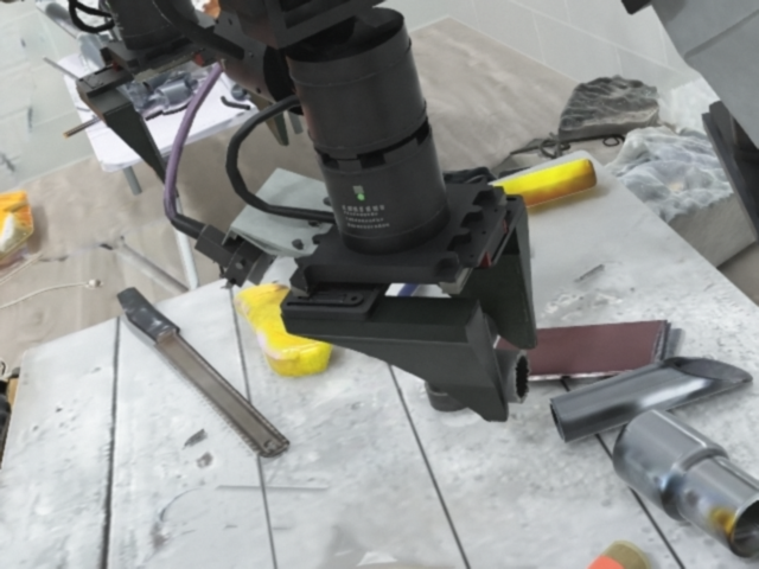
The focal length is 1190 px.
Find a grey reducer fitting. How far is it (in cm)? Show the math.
Location: (677, 452)
Edge pixels: (672, 519), (719, 445)
Span in pixels = sqrt((719 - 672)^2 + (519 - 445)^2) = 88 px
Real span: about 4.1 cm
Distance from the camera = focal length * real span / span in pixels = 1190 * 4.1 / 88 = 55.4 cm
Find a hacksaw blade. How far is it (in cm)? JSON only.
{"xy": [129, 300], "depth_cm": 96.1}
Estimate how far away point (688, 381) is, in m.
0.636
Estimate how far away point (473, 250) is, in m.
0.573
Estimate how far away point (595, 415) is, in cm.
63.6
